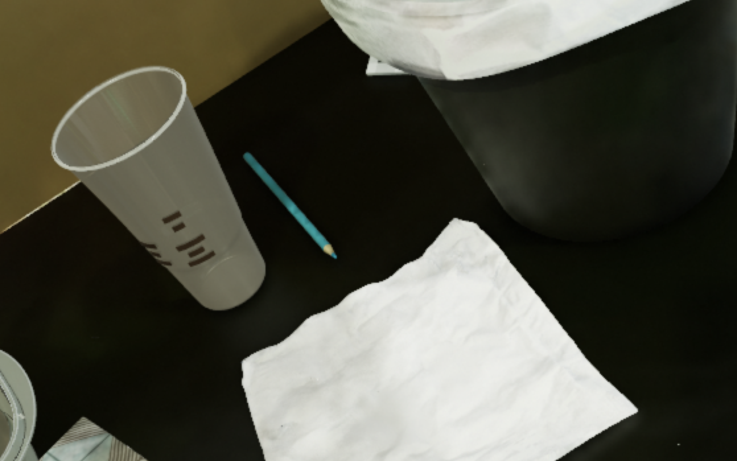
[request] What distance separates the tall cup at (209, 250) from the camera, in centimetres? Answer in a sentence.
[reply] The tall cup at (209, 250) sits about 69.7 centimeters away.
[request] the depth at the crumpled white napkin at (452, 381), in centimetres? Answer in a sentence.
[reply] I'd estimate 62.5 centimeters.
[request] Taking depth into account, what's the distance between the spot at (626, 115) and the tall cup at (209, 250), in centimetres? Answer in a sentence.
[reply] That's roughly 30.0 centimeters.
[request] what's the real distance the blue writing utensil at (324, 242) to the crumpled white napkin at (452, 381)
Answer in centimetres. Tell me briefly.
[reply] Close to 17.5 centimeters.
